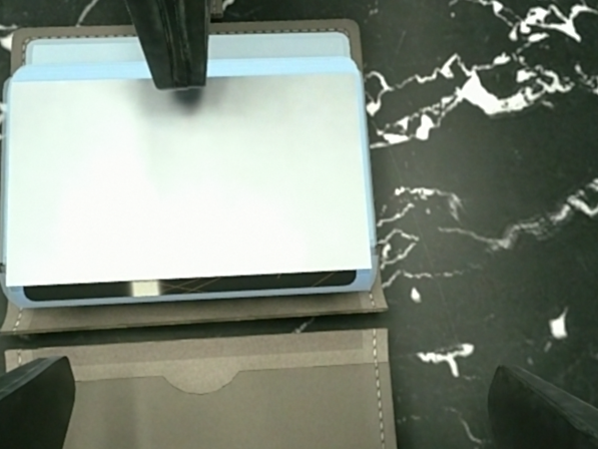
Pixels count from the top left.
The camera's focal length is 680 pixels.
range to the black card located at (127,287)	17 cm
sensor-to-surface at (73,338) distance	19 cm
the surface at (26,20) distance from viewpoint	21 cm
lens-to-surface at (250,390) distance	19 cm
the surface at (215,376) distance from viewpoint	19 cm
